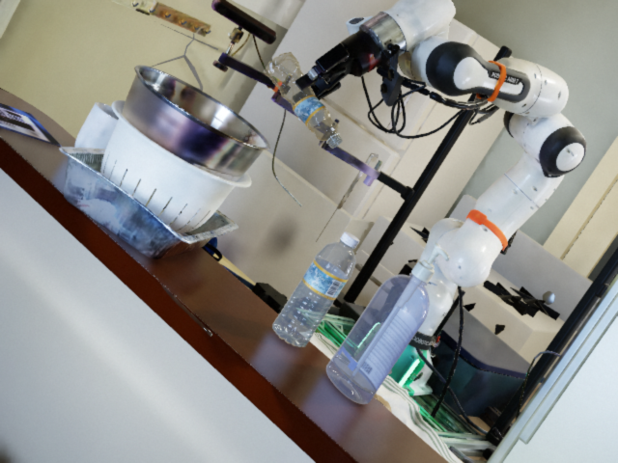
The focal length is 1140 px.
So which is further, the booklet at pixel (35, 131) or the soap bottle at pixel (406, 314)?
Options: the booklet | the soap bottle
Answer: the booklet
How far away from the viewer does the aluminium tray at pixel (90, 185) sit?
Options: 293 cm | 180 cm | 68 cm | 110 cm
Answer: 180 cm
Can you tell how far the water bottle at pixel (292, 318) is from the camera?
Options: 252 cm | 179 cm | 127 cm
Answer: 179 cm
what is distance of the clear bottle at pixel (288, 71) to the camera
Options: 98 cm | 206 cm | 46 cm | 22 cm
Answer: 206 cm
